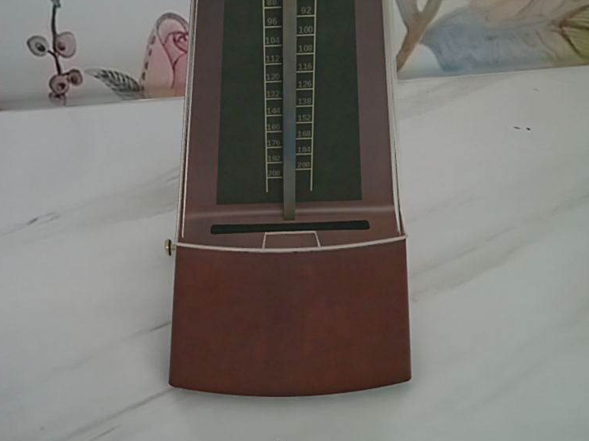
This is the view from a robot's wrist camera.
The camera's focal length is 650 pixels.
> does point 7,121 exceed 20 centimetres in distance from the camera
Write 1 for yes and 0 for no.
1
> does point 421,440 exceed 10 centimetres in distance from the camera
Write 1 for yes and 0 for no.
1
> does the brown metronome @ 338,322 exceed 10 centimetres in distance from the camera
Write 1 for yes and 0 for no.
1
